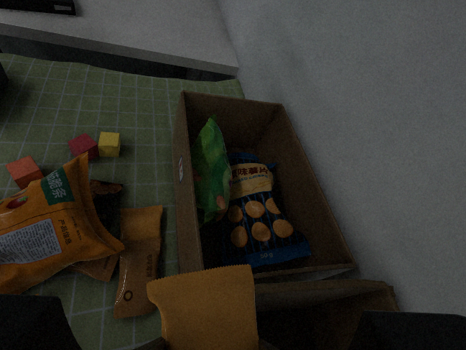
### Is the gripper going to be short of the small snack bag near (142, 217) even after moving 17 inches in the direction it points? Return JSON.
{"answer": false}

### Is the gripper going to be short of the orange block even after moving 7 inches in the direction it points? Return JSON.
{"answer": true}

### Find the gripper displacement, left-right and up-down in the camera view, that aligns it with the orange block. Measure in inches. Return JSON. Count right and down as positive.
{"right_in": -12.3, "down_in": -0.7}

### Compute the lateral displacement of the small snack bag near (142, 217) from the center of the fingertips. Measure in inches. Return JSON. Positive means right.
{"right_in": -5.2}

